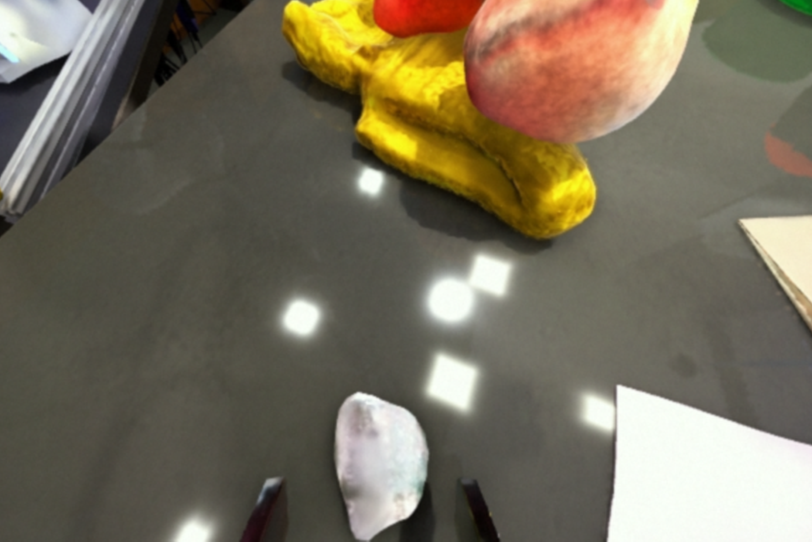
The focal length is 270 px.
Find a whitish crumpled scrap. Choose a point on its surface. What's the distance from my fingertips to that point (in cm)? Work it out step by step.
Where the fingertips would meet: pixel (371, 486), depth ≈ 10.1 cm
Whitish crumpled scrap: pixel (374, 437), depth ≈ 12.4 cm
Ahead = object depth − fingertip depth = 12.4 − 10.1 = 2.3 cm
Right of the fingertips ≈ 0.1 cm
Down from the fingertips ≈ -0.3 cm
Total distance = √(ahead² + right² + down²) = √(2.3² + 0.1² + (-0.3)²) = 2.3 cm
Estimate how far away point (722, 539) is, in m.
0.115
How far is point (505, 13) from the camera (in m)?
0.103
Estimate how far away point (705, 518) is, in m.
0.118
